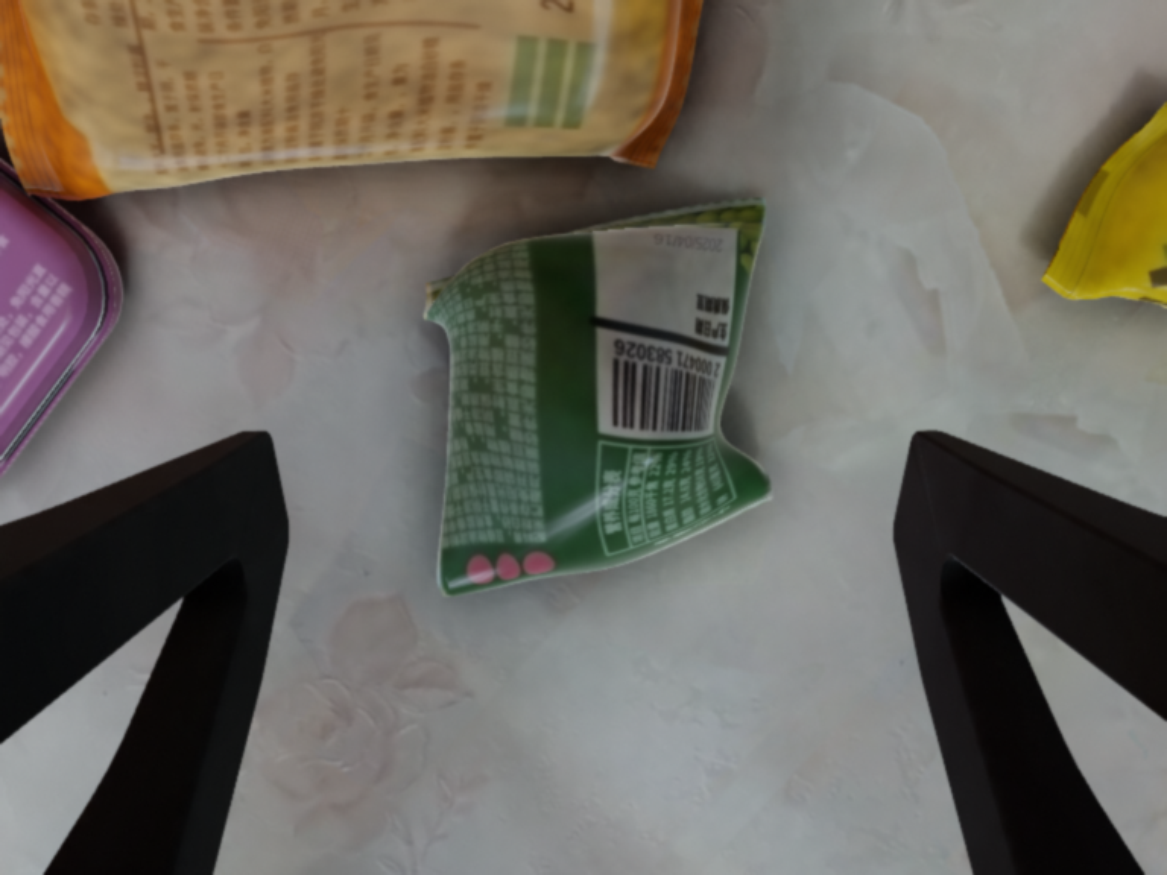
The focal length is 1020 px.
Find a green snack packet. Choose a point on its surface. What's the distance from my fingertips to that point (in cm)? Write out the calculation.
Where the fingertips would meet: at (591, 481), depth ≈ 11.1 cm
Green snack packet: at (590, 439), depth ≈ 15.1 cm
Ahead = object depth − fingertip depth = 15.1 − 11.1 = 4.0 cm
Right of the fingertips ≈ 0.0 cm
Down from the fingertips ≈ -0.4 cm
Straight-line distance = √(ahead² + right² + down²) = √(4.0² + 0.0² + (-0.4)²) = 4.0 cm
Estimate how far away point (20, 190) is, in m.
0.17
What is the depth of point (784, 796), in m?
0.20
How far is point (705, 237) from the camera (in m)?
0.16
